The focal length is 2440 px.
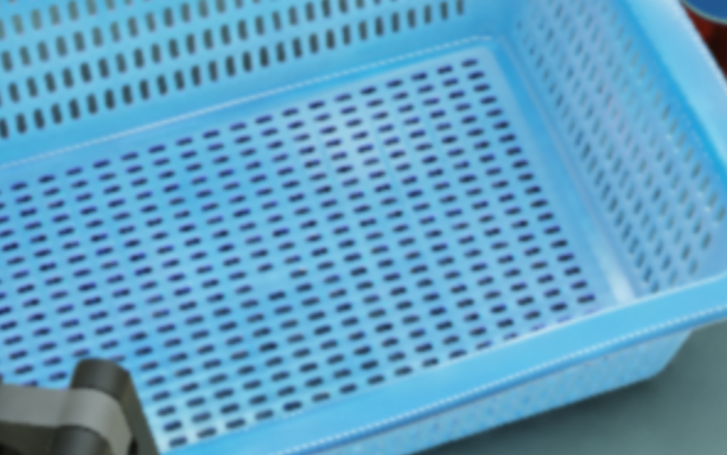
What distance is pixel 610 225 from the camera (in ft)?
3.358

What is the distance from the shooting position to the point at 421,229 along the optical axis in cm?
103.2

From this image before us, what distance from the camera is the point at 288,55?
3.507ft

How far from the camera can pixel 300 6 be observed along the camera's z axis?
1056 millimetres

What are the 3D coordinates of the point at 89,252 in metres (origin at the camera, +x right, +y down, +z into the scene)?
(-0.114, 0.010, 1.023)

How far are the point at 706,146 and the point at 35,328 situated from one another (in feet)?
0.926

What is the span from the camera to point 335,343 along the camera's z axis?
100.5cm

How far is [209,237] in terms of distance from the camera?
1029 millimetres

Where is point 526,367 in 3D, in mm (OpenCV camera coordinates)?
(58, 50, 874)

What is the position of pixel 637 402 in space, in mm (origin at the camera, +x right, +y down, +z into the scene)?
(111, 71, 990)

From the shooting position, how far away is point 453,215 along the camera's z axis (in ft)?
3.425

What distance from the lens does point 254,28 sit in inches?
41.53

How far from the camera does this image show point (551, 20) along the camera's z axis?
3.435 ft
